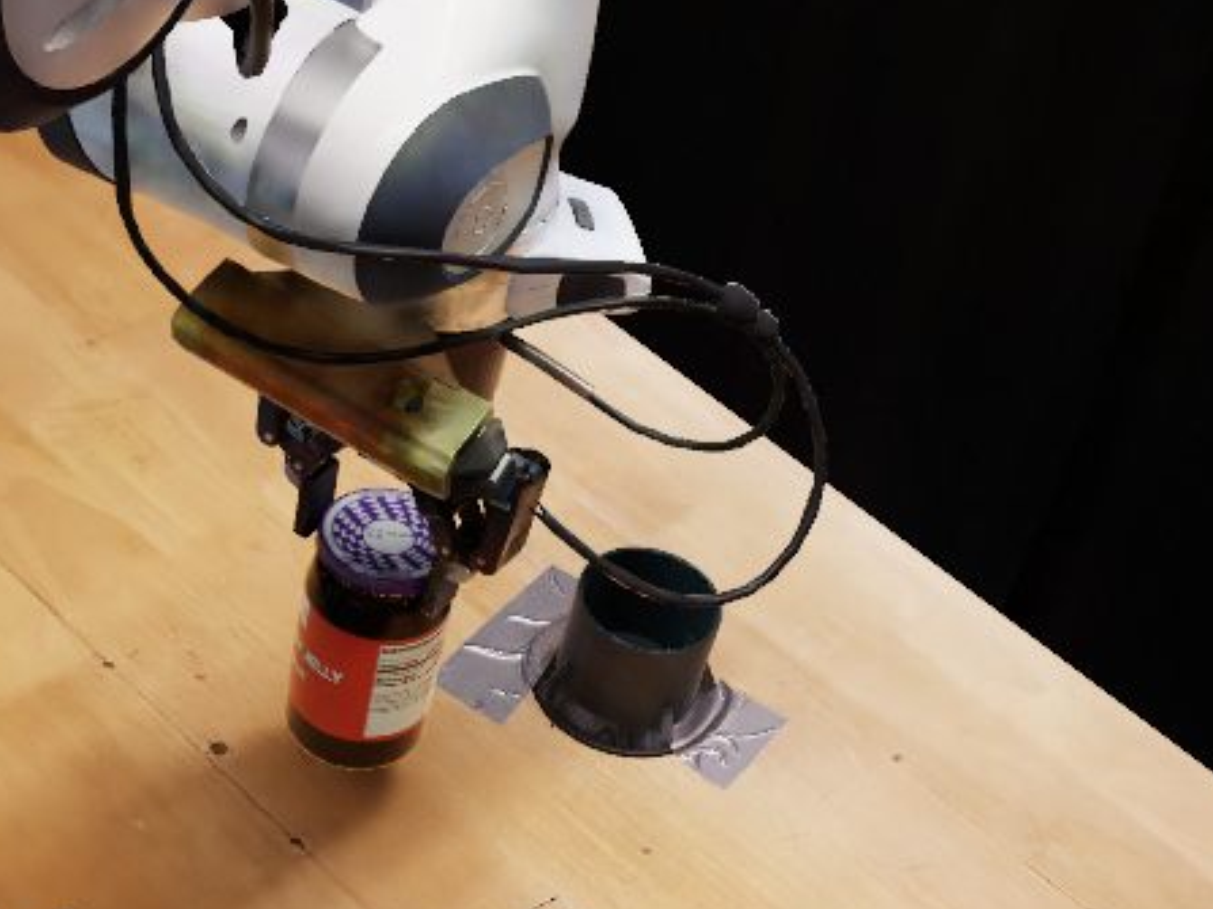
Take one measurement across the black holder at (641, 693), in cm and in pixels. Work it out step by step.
Physical size ≈ 16.5 cm
Edge pixels: (483, 626), (767, 708)
Size in pixels = √((767 - 483)² + (708 - 626)²) = 296 px
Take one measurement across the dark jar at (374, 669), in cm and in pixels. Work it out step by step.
Physical size ≈ 7.1 cm
Edge pixels: (293, 652), (436, 683)
Size in pixels = √((436 - 293)² + (683 - 652)²) = 146 px
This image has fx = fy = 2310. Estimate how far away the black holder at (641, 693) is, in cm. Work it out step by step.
Depth = focal length · physical size / size in pixels = 2310 · 16.5 / 296 = 128.8 cm
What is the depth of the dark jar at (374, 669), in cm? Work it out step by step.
Depth = focal length · physical size / size in pixels = 2310 · 7.1 / 146 = 112.3 cm
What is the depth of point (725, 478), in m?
1.422
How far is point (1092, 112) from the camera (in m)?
1.468
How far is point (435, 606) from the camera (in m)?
1.063
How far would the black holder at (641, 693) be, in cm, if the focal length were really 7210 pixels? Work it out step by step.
Depth = focal length · physical size / size in pixels = 7210 · 16.5 / 296 = 401.9 cm
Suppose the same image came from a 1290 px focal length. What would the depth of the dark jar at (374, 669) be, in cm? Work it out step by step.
Depth = focal length · physical size / size in pixels = 1290 · 7.1 / 146 = 62.7 cm
